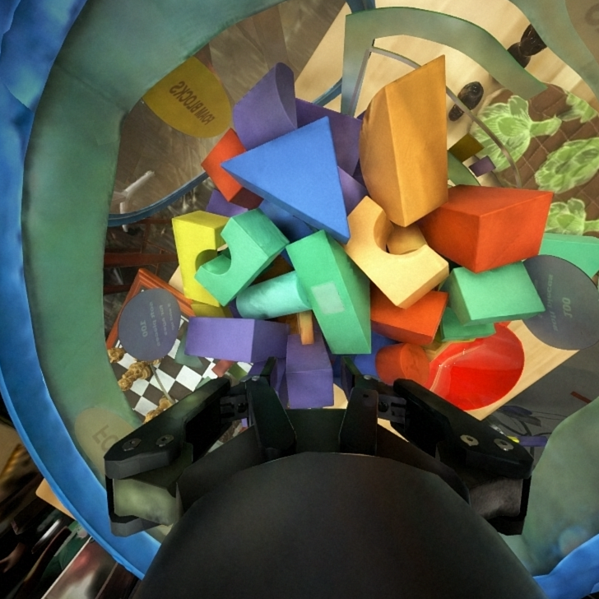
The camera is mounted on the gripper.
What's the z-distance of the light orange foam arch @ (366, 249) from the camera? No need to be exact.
15 centimetres
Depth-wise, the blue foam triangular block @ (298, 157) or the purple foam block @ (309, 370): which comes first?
the blue foam triangular block
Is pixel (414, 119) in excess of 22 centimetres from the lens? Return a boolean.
false
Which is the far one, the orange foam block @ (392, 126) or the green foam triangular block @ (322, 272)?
the green foam triangular block
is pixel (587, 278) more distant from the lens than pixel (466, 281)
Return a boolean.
false
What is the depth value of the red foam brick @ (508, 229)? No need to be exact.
12 centimetres
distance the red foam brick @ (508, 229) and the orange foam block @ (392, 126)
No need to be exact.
9 centimetres
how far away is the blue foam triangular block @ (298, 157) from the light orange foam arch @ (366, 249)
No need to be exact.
7 centimetres
